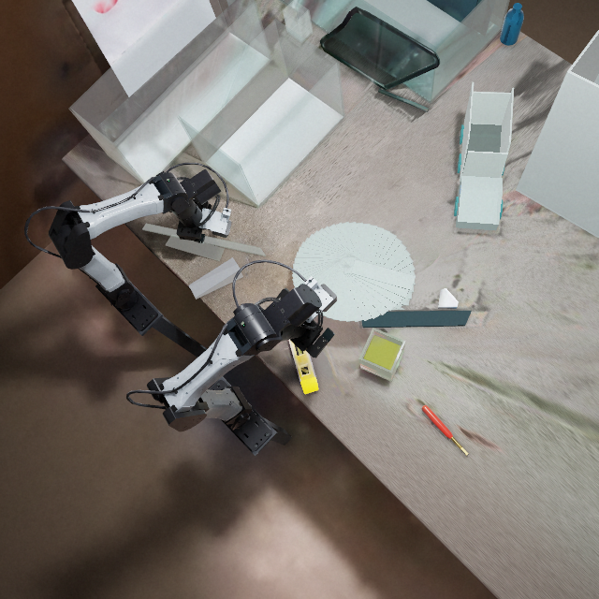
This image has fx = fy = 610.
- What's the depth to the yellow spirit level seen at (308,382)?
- 1.57 m
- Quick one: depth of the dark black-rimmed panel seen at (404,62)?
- 1.66 m
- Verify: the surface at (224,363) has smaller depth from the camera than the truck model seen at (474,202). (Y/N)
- Y
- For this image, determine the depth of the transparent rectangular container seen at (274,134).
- 1.55 m
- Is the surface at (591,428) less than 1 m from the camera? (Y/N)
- N
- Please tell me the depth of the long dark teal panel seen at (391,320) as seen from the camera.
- 1.59 m
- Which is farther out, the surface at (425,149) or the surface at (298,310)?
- The surface at (425,149)
